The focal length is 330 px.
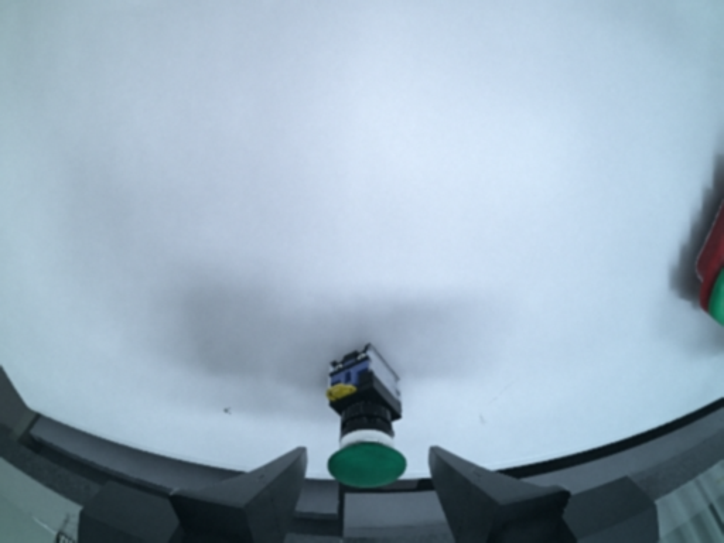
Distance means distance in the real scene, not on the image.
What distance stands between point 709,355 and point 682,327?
120 mm

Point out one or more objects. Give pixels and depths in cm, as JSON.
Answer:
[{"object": "green button", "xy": [369, 416], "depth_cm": 15.6}]

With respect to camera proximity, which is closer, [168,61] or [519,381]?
[168,61]

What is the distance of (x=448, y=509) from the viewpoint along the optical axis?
11.2cm

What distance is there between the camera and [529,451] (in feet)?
0.852

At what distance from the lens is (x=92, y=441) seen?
0.276 meters

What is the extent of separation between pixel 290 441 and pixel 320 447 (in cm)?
2.5

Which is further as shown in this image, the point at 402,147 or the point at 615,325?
the point at 615,325

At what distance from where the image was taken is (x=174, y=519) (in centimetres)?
6.5

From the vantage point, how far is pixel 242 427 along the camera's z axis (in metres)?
0.235

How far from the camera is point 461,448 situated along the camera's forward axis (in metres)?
0.249

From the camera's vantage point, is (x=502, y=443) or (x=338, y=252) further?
(x=502, y=443)

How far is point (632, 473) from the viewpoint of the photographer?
0.814 ft

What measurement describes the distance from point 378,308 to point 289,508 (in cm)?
11.4

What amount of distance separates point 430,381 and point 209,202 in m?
0.173

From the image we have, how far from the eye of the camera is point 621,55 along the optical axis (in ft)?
0.380

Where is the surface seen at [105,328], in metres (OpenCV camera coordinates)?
(-0.193, 0.043, 0.195)

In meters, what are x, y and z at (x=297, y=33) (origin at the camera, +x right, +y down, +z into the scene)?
(-0.029, -0.108, 0.121)
